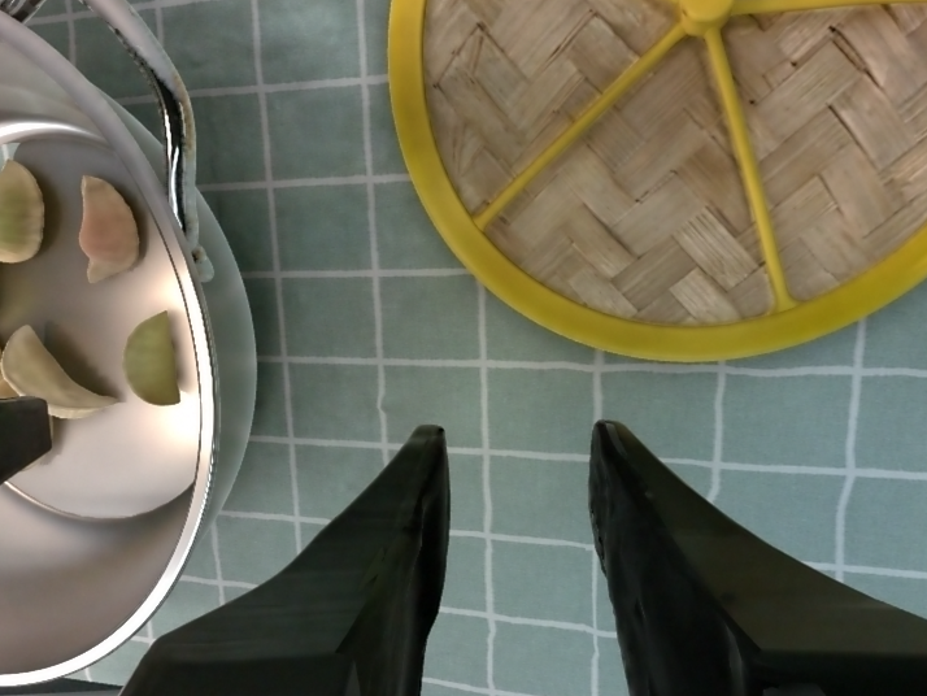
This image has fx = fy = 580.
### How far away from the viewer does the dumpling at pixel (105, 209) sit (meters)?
Maybe 0.263 m.

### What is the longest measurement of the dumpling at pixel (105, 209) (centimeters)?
I'd guess 4.4 cm.

